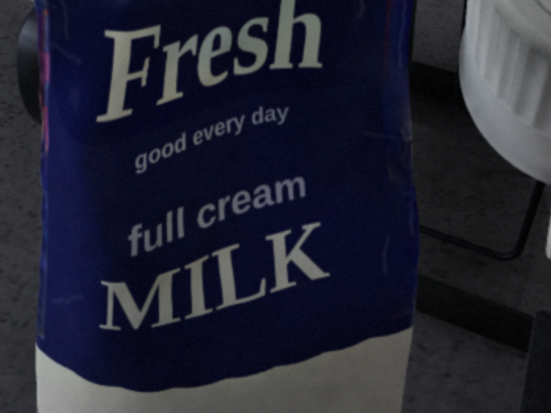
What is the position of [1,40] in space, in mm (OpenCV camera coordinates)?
(-130, -79, 454)

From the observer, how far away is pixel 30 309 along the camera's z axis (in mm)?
319

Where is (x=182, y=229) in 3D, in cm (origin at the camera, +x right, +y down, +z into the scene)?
(-1.4, 0.3, 14.8)

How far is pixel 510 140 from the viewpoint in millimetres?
292

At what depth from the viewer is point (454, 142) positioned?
0.412 m

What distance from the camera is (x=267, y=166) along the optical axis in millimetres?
153

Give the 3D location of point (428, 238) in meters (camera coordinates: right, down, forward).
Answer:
(0.053, 0.011, 0.364)

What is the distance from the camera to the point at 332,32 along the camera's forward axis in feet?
0.474

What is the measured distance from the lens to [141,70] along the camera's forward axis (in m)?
0.131

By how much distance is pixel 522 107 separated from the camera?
0.857 feet

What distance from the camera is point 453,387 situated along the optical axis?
31.1 cm

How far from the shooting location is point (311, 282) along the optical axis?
6.49 inches
